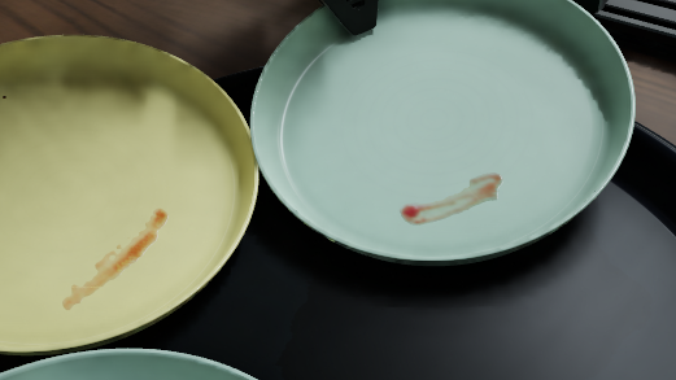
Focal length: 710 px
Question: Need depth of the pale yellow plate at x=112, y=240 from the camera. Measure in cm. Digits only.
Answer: 33.0

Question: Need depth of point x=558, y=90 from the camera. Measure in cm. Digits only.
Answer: 36.3

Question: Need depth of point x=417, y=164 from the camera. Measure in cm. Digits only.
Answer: 35.1

